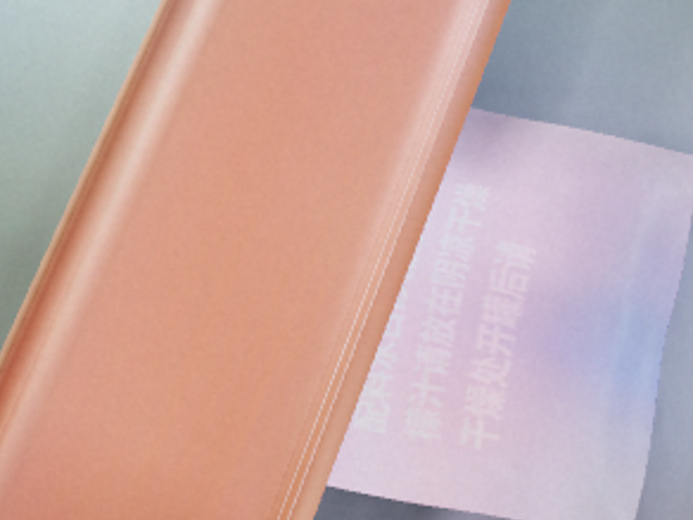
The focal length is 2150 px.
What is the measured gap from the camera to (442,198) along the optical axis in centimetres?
61.9

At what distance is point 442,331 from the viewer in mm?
594

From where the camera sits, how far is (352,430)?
1.967 feet

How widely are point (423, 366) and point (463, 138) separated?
0.253 ft

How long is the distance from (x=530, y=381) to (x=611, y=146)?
7.9cm

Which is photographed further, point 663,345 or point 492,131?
point 492,131

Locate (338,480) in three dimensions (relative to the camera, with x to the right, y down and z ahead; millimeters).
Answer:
(-2, 62, 600)

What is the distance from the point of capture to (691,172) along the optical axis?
1.979 ft

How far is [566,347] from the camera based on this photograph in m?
0.58

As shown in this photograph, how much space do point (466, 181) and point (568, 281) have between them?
1.97 inches

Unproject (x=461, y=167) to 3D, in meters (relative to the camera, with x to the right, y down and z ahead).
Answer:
(0.033, -0.027, 0.624)

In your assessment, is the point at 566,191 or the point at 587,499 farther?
the point at 566,191

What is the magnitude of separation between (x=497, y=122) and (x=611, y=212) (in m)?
0.06

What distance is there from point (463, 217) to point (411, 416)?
6.1cm

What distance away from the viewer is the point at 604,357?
574 mm

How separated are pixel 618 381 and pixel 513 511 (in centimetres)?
4.4

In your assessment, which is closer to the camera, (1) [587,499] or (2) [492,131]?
(1) [587,499]

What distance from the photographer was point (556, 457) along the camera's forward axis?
56.7cm

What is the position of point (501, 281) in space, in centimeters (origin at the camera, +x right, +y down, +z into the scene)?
(4.3, 0.6, 59.4)

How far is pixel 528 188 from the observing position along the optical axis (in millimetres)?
608

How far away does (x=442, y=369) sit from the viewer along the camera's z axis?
589mm
